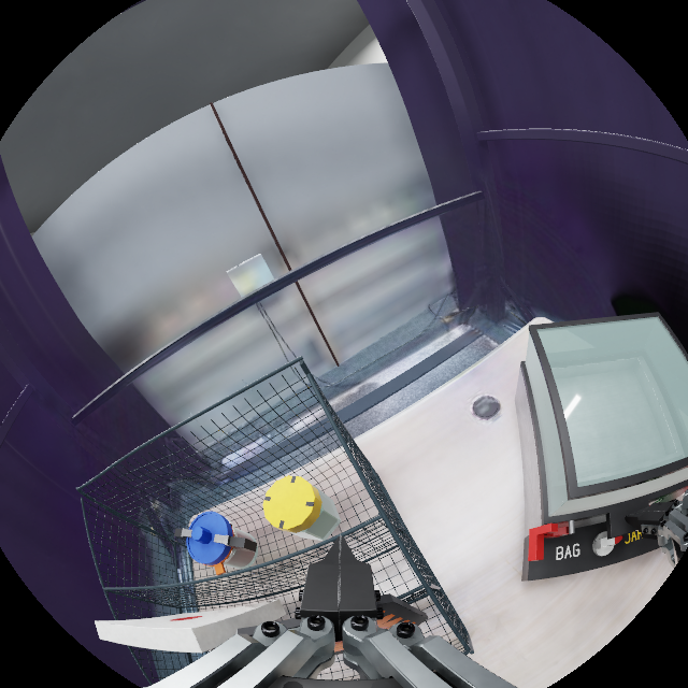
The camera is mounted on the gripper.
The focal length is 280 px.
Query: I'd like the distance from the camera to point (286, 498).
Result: about 25.2 cm
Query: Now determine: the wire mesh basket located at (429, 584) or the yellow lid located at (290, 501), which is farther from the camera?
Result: the yellow lid
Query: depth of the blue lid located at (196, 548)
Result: about 22.8 cm
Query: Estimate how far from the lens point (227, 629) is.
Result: about 12.4 cm
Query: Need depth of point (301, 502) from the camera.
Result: about 24.4 cm
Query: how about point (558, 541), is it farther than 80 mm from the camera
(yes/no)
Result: yes
